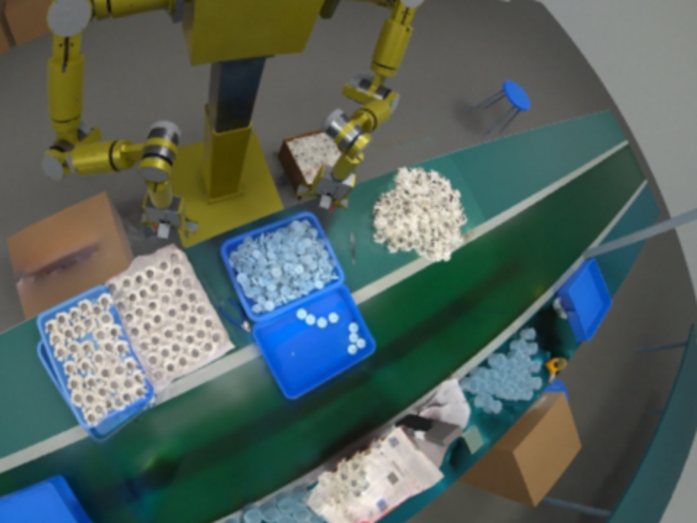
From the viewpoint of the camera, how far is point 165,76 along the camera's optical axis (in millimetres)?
1859

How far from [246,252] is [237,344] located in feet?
0.898

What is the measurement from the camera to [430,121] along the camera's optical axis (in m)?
2.567

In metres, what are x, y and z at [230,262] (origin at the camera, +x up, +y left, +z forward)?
(-0.003, 0.348, 1.005)

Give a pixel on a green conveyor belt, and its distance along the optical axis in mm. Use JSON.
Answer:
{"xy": [276, 441], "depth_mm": 949}

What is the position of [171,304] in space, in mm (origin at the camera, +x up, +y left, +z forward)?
(-123, 500, 914)

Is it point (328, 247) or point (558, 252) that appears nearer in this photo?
point (328, 247)

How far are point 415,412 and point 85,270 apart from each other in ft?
4.630

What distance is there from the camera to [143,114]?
1.754 metres

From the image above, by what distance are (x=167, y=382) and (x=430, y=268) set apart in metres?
0.971

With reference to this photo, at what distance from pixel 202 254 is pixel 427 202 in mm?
841

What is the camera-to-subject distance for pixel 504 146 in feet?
5.535

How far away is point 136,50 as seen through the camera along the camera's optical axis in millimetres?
1819

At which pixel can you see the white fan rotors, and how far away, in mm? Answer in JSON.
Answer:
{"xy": [82, 327], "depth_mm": 754}

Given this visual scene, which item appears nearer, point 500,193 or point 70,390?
point 70,390

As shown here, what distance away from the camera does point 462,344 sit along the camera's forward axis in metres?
1.272

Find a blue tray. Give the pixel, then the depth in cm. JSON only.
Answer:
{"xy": [311, 357], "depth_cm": 105.3}

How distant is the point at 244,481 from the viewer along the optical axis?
0.880 m

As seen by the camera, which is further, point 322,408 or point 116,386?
point 322,408

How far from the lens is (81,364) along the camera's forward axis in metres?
0.736
